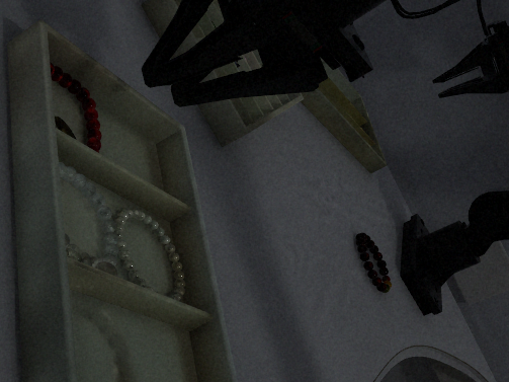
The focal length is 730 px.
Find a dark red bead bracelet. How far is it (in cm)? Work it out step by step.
Pixel: (362, 242)
Edge pixels: (359, 233), (388, 291)
Span in the image = sqrt((388 - 359)**2 + (291 - 233)**2) = 65 px
True span ~ 7.2 cm
Depth = focal length * true span / span in the image = 730 * 7.2 / 65 = 80.9 cm
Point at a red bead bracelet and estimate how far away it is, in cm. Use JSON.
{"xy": [75, 84], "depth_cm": 43.3}
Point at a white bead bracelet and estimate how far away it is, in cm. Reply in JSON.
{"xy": [164, 238], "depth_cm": 44.6}
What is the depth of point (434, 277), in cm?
97.7
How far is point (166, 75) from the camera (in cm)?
38.6
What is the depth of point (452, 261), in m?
0.963
